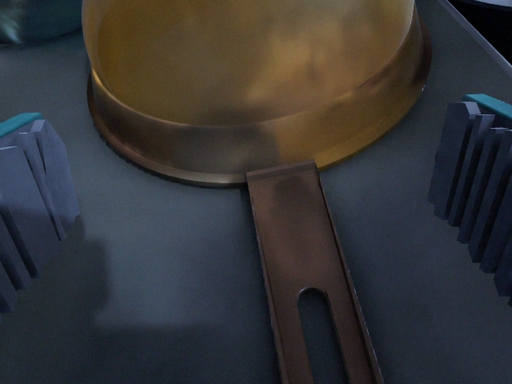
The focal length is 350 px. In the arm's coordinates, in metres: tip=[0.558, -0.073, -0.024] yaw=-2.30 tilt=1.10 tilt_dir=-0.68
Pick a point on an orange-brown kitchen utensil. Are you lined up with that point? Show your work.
Orange-brown kitchen utensil: pixel (266, 123)
Spot straight below the gripper: (274, 258)
Error right in the image ≈ 0.000 m
Error up in the image ≈ 0.047 m
Image right, in the arm's axes = (cos(yaw), sin(yaw)) = (cos(-2.30), sin(-2.30)) = (-0.666, -0.746)
Image up, in the arm's axes = (-sin(yaw), cos(yaw)) = (0.746, -0.666)
Move = error right × image right + error up × image up = 0.000 × (-0.666, -0.746) + 0.047 × (0.746, -0.666) = (0.035, -0.031) m
New position = tip + move = (0.558, -0.073) + (0.035, -0.031) = (0.593, -0.104) m
Length of the move = √(0.035² + (-0.031)²) = 0.047 m
Lined up (within 0.02 m)? 0.047 ≥ 0.02, so no
